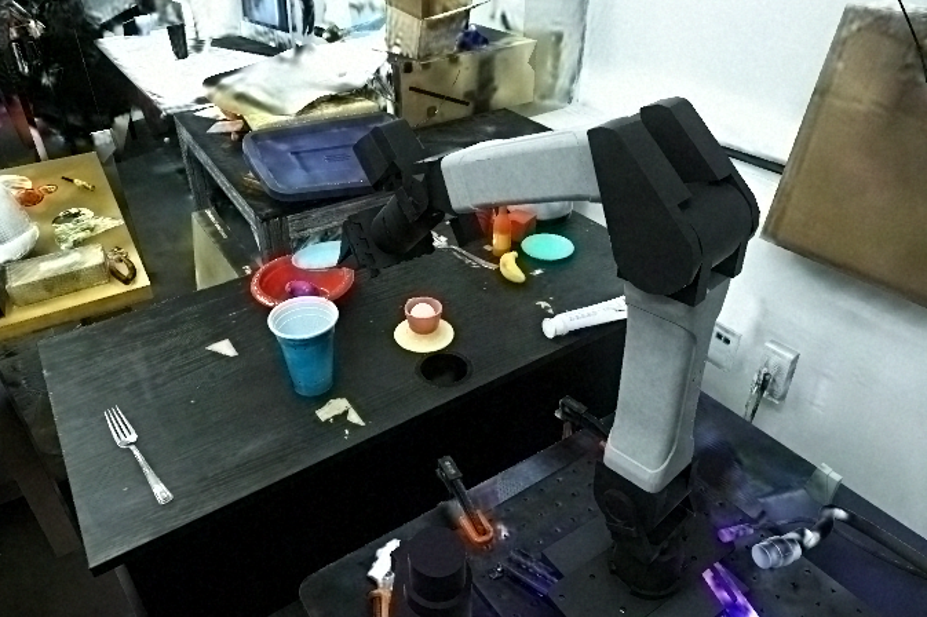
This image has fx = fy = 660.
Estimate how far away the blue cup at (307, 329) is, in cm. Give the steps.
True size: about 14.1 cm
Opposite edges: (294, 297), (331, 386)
Size in the image = sqrt((331 - 294)^2 + (386 - 297)^2) = 96 px
Distance from the camera = focal length * true size / size in the image = 660 * 14.1 / 96 = 96.9 cm
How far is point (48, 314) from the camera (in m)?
1.134
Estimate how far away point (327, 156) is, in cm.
140.2
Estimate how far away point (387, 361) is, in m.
1.023
